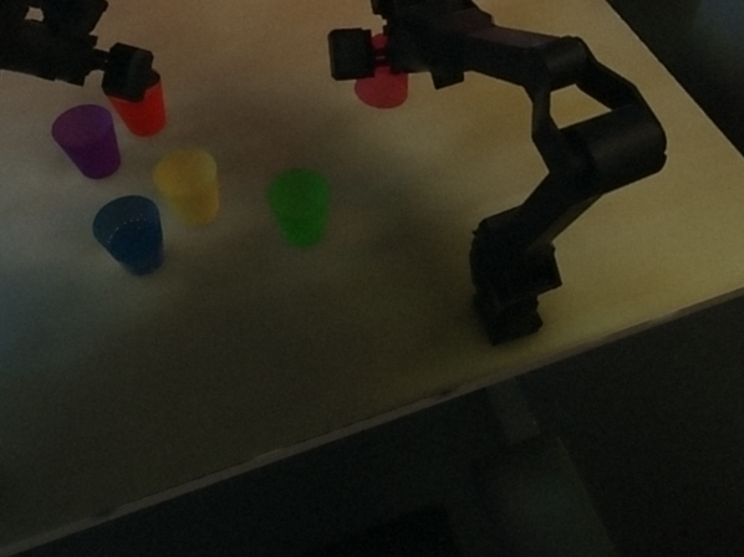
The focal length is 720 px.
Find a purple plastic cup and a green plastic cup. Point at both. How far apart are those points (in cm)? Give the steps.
Purple plastic cup: pixel (97, 152), depth ≈ 94.5 cm
Green plastic cup: pixel (310, 193), depth ≈ 93.5 cm
Gap in the image plane ≈ 28.4 cm
Depth gap = 94.5 - 93.5 = 1.0 cm
Total distance = √(gap in the image plane² + depth gap²) = √(28.4² + 1.0²) = 28.4 cm
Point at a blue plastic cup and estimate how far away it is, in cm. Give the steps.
Location: (123, 230)
Edge pixels: (108, 202), (162, 262)
Apparent size = √((162 - 108)² + (262 - 202)²) = 81 px
Actual size ≈ 9.8 cm
Depth = focal length × actual size / apparent size = 720 × 9.8 / 81 = 87.1 cm
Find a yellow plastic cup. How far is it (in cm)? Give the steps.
Location: (174, 180)
Edge pixels: (183, 149), (188, 224)
Apparent size = √((188 - 183)² + (224 - 149)²) = 75 px
Actual size ≈ 9.8 cm
Depth = focal length × actual size / apparent size = 720 × 9.8 / 75 = 94.1 cm
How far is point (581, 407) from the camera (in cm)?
155.8
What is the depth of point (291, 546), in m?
1.374
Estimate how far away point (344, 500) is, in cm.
142.8
